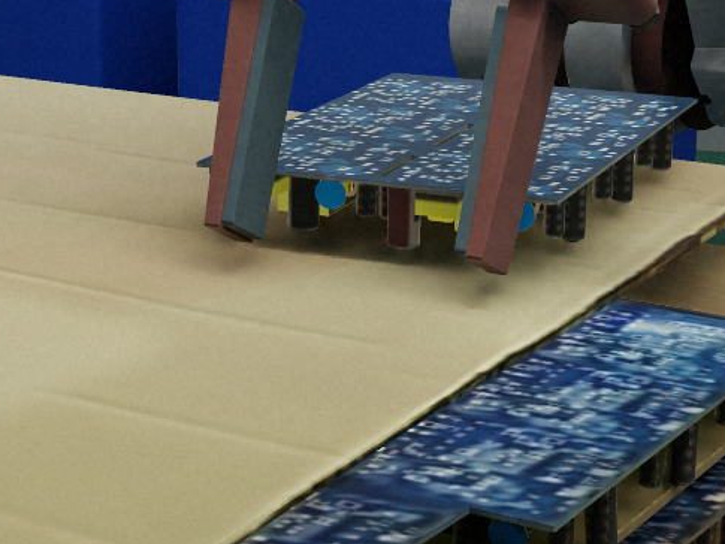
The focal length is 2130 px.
When the surface at [238, 501] and the surface at [646, 325] are compared by distance to the camera, the closer is the surface at [238, 501].
When the surface at [371, 132] and the surface at [473, 353] are compared by distance to the camera, the closer is the surface at [473, 353].
When the surface at [136, 133] and the surface at [314, 263] are compared by distance to the camera, the closer is the surface at [314, 263].
